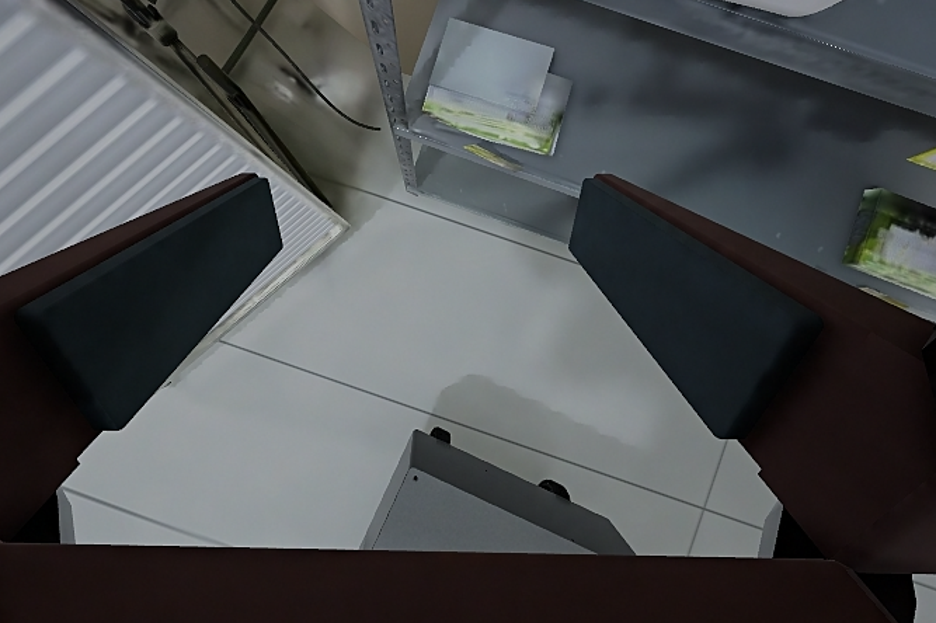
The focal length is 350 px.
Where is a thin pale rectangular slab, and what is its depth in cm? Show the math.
Position in the image: (524, 61)
Edge pixels: (439, 51), (544, 82)
Size in the image = √((544 − 439)² + (82 − 51)²) = 109 px
Real size ≈ 19.3 cm
Distance = focal length × real size / size in the image = 350 × 19.3 / 109 = 62.0 cm
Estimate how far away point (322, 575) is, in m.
0.017
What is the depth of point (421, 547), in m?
0.712
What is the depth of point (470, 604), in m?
0.016
